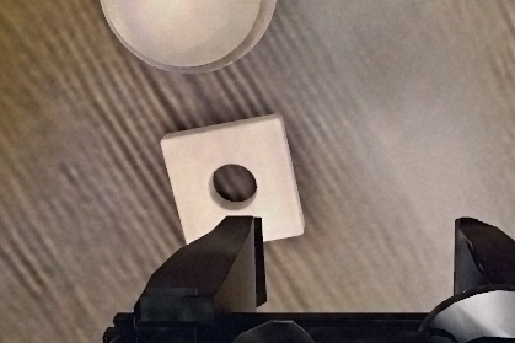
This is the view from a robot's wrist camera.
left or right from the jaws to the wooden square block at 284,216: Left
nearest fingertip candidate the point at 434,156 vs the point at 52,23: The point at 434,156
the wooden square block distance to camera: 10 in
